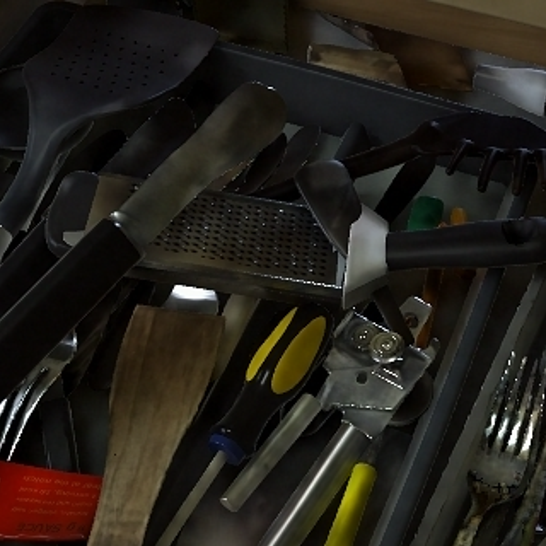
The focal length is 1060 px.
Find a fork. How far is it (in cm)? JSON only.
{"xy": [55, 360], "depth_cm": 52.7}
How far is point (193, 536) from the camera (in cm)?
51.6
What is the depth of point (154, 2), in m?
0.73
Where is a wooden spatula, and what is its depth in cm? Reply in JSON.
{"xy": [154, 418], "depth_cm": 51.9}
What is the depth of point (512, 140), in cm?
60.1
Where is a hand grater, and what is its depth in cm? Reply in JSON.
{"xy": [280, 238], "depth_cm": 57.1}
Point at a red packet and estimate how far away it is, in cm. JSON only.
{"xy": [7, 511], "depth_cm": 50.0}
